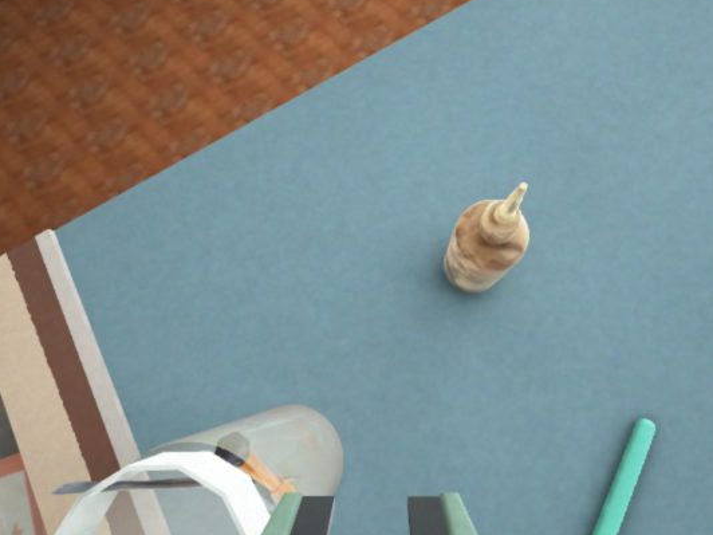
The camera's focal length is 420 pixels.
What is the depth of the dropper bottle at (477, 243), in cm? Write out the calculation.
Physical span ≈ 3.5 cm
Edges: (454, 229), (513, 265)
Span in the image = sqrt((513 - 454)^2 + (265 - 229)^2) = 69 px
Depth = focal length * physical span / span in the image = 420 * 3.5 / 69 = 21.3 cm
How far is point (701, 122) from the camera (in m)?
0.30
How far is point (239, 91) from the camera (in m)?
1.52
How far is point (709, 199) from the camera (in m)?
0.29
